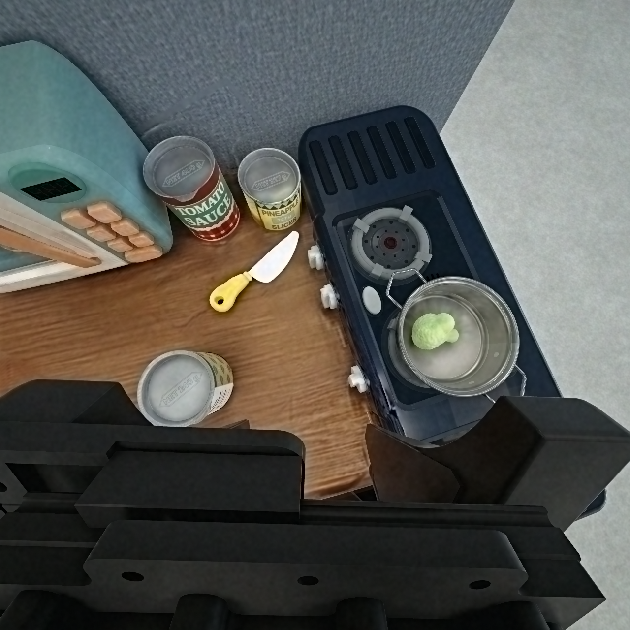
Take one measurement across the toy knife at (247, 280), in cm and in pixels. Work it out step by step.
Real size: about 12.1 cm
Opposite edges: (212, 307), (296, 245)
Apparent size = sqrt((296 - 212)^2 + (307 - 245)^2) = 104 px
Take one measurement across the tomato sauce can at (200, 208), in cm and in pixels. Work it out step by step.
Real size: about 6.0 cm
Opposite edges: (181, 220), (230, 191)
Apparent size = sqrt((230 - 181)^2 + (220 - 191)^2) = 57 px
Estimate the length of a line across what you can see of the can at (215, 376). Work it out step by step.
Real size: about 5.9 cm
Opposite edges: (209, 352), (223, 407)
Apparent size = sqrt((223 - 209)^2 + (407 - 352)^2) = 57 px
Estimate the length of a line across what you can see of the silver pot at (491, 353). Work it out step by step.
Real size: about 9.9 cm
Opposite edges: (444, 276), (469, 396)
Apparent size = sqrt((469 - 444)^2 + (396 - 276)^2) = 123 px
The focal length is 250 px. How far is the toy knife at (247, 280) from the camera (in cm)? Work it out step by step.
Depth = focal length * real size / apparent size = 250 * 12.1 / 104 = 29.1 cm
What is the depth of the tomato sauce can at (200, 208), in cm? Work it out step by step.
Depth = focal length * real size / apparent size = 250 * 6.0 / 57 = 26.3 cm
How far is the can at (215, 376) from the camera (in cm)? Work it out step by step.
Depth = focal length * real size / apparent size = 250 * 5.9 / 57 = 25.9 cm
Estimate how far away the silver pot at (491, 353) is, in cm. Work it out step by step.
Depth = focal length * real size / apparent size = 250 * 9.9 / 123 = 20.1 cm
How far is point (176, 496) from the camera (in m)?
0.033
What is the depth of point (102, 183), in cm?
18.0
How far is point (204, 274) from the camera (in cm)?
29.3
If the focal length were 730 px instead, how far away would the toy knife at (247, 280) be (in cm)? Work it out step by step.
Depth = focal length * real size / apparent size = 730 * 12.1 / 104 = 84.9 cm
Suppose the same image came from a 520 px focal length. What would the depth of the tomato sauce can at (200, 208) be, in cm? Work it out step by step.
Depth = focal length * real size / apparent size = 520 * 6.0 / 57 = 54.7 cm
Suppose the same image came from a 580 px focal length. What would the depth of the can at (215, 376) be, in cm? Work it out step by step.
Depth = focal length * real size / apparent size = 580 * 5.9 / 57 = 60.0 cm
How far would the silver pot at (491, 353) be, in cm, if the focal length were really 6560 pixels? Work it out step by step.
Depth = focal length * real size / apparent size = 6560 * 9.9 / 123 = 528.0 cm
